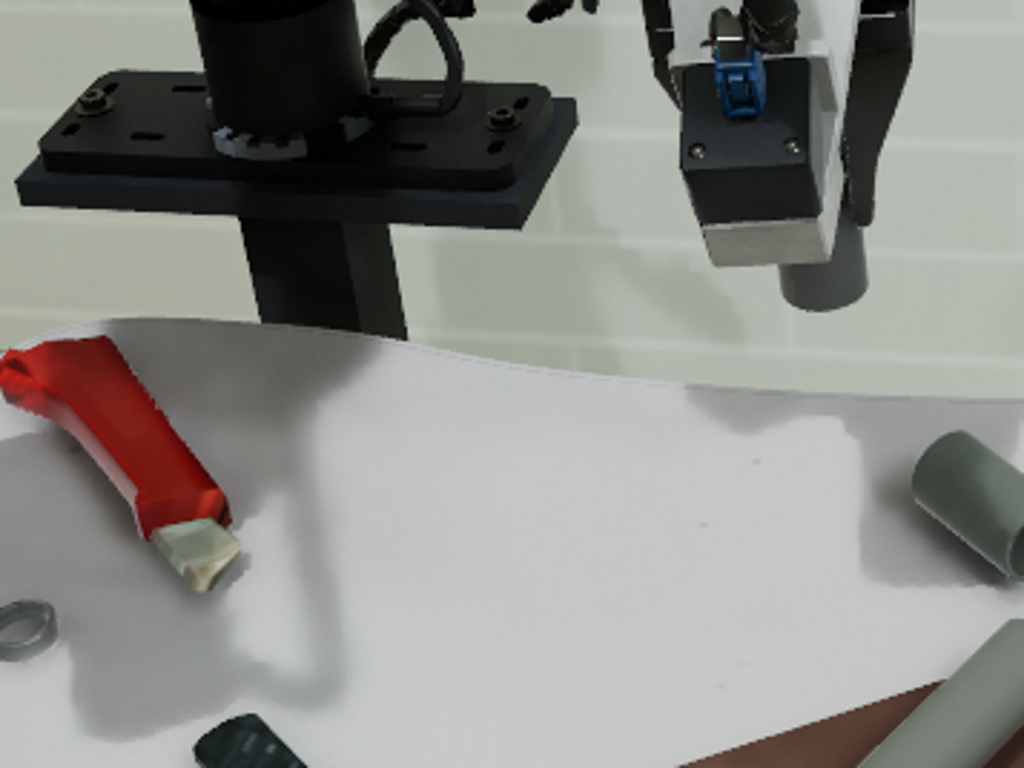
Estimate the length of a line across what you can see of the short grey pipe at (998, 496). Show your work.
Actual span: about 2.5 cm
Edges: (965, 541), (1018, 470)
Apparent span = sqrt((1018 - 965)^2 + (541 - 470)^2) = 89 px
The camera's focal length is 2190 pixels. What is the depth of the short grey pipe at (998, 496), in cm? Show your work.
Depth = focal length * actual span / apparent span = 2190 * 2.5 / 89 = 61.5 cm
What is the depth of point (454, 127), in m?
0.862
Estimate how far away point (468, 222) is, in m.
0.836
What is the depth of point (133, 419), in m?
0.697
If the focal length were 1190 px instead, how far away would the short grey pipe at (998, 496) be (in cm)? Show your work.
Depth = focal length * actual span / apparent span = 1190 * 2.5 / 89 = 33.4 cm
